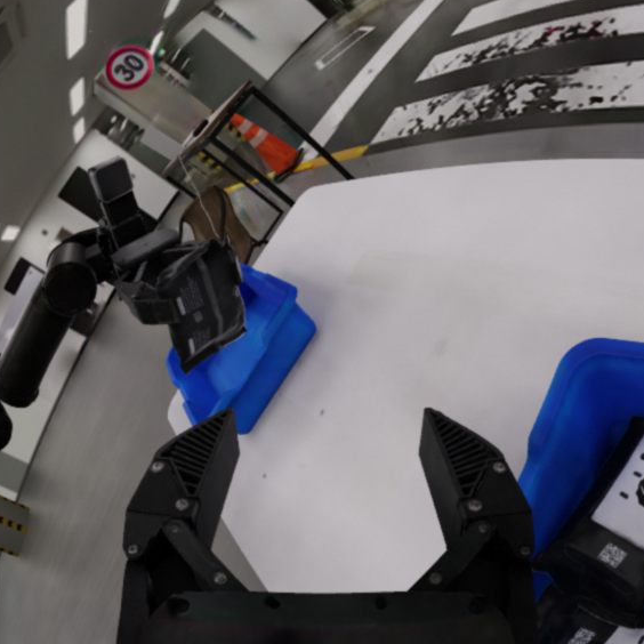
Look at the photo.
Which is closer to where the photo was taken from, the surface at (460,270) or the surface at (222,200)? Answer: The surface at (460,270).
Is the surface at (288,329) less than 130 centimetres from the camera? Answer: Yes.
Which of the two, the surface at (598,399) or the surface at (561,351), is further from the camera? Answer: The surface at (561,351).
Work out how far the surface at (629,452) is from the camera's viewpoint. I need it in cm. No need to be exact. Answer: Around 21 centimetres.
